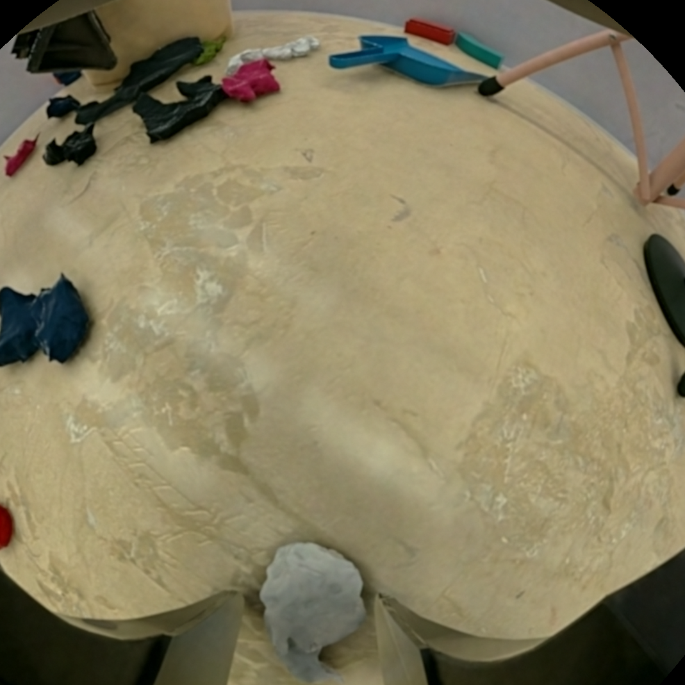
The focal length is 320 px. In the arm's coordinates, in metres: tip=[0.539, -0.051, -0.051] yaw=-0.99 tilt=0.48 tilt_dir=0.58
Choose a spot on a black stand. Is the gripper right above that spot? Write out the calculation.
Black stand: at (656, 254)
Going straight down, the gripper lands at: (307, 581)
Error right in the image ≈ 0.282 m
Error up in the image ≈ 0.188 m
Image right, in the arm's axes = (cos(yaw), sin(yaw)) = (cos(-0.99), sin(-0.99)) = (0.549, -0.836)
Image up, in the arm's axes = (-sin(yaw), cos(yaw)) = (0.836, 0.549)
Move = error right × image right + error up × image up = 0.282 × (0.549, -0.836) + 0.188 × (0.836, 0.549) = (0.312, -0.133) m
New position = tip + move = (0.539, -0.051) + (0.312, -0.133) = (0.851, -0.184) m
Length of the move = √(0.312² + (-0.133)²) = 0.339 m
Lined up (within 0.02 m)? 0.339 ≥ 0.02, so no
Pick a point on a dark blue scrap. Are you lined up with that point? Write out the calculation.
Dark blue scrap: at (63, 324)
Going straight down, the gripper lands at: (307, 581)
Error right in the image ≈ -0.125 m
Error up in the image ≈ 0.110 m
Image right, in the arm's axes = (cos(yaw), sin(yaw)) = (cos(-0.99), sin(-0.99)) = (0.549, -0.836)
Image up, in the arm's axes = (-sin(yaw), cos(yaw)) = (0.836, 0.549)
Move = error right × image right + error up × image up = -0.125 × (0.549, -0.836) + 0.110 × (0.836, 0.549) = (0.023, 0.165) m
New position = tip + move = (0.539, -0.051) + (0.023, 0.165) = (0.562, 0.114) m
Length of the move = √(0.023² + 0.165²) = 0.167 m
Lined up (within 0.02 m)? 0.167 ≥ 0.02, so no
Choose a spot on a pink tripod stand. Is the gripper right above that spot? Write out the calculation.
Pink tripod stand: at (508, 79)
Going straight down, the gripper lands at: (307, 581)
Error right in the image ≈ 0.168 m
Error up in the image ≈ 0.348 m
Image right, in the arm's axes = (cos(yaw), sin(yaw)) = (cos(-0.99), sin(-0.99)) = (0.549, -0.836)
Image up, in the arm's axes = (-sin(yaw), cos(yaw)) = (0.836, 0.549)
Move = error right × image right + error up × image up = 0.168 × (0.549, -0.836) + 0.348 × (0.836, 0.549) = (0.383, 0.051) m
New position = tip + move = (0.539, -0.051) + (0.383, 0.051) = (0.922, 0.000) m
Length of the move = √(0.383² + 0.051²) = 0.386 m
Lined up (within 0.02 m)? 0.386 ≥ 0.02, so no
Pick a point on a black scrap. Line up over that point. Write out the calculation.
Black scrap: at (158, 119)
Going straight down, the gripper lands at: (307, 581)
Error right in the image ≈ -0.123 m
Error up in the image ≈ 0.289 m
Image right, in the arm's axes = (cos(yaw), sin(yaw)) = (cos(-0.99), sin(-0.99)) = (0.549, -0.836)
Image up, in the arm's axes = (-sin(yaw), cos(yaw)) = (0.836, 0.549)
Move = error right × image right + error up × image up = -0.123 × (0.549, -0.836) + 0.289 × (0.836, 0.549) = (0.174, 0.261) m
New position = tip + move = (0.539, -0.051) + (0.174, 0.261) = (0.713, 0.210) m
Length of the move = √(0.174² + 0.261²) = 0.314 m
Already lined up (within 0.02 m)? 0.314 ≥ 0.02, so no
